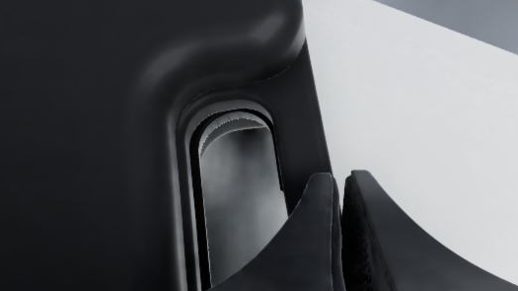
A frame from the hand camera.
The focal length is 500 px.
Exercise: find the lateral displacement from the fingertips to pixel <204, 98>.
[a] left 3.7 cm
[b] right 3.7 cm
a
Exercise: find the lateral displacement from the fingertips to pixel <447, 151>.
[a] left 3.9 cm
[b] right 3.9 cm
b
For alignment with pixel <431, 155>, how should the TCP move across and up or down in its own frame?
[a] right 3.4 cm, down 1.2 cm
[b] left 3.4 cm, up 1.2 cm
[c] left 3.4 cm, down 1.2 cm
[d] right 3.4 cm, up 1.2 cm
a
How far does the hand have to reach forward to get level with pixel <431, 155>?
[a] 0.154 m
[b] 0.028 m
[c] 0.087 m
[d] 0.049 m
d
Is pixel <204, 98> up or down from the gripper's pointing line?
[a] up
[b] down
a
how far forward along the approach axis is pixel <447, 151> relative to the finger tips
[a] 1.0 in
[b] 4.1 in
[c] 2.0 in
c
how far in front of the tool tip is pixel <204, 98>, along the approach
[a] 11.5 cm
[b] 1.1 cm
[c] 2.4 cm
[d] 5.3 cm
c
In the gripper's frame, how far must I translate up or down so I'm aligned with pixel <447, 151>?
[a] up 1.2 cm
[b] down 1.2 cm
b
